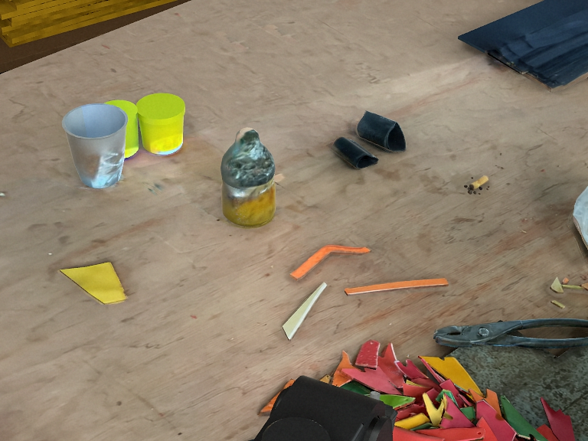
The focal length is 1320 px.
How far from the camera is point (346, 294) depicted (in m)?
1.365

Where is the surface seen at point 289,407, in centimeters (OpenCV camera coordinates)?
(-0.3, 12.2, 85.6)

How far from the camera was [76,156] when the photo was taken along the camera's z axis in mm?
1478

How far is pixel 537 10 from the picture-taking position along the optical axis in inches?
71.41

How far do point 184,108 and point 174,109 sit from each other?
1.2 centimetres

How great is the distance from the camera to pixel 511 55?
1715 mm

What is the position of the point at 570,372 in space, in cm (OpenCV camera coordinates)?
(26.3, 14.5, 125.3)

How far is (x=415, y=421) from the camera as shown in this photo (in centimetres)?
116.3

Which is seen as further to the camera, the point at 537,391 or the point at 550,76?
the point at 550,76

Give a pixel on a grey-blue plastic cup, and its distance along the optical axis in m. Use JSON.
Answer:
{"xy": [85, 137], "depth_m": 1.450}

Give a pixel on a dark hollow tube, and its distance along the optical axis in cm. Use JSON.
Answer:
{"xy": [368, 128], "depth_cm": 158.5}

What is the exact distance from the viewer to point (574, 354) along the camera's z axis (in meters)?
1.274

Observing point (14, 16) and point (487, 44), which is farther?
point (14, 16)

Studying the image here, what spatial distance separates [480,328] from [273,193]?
29.3 centimetres

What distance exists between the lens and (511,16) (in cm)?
179.9

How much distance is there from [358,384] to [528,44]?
67.1cm

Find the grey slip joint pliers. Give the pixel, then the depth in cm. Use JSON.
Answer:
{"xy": [456, 334], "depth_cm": 128.6}

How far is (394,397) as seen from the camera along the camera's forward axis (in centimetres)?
120.2

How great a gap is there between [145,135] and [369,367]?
0.449 metres

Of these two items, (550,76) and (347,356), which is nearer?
(347,356)

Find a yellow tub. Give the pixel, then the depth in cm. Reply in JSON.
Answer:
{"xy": [154, 116], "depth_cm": 153.1}
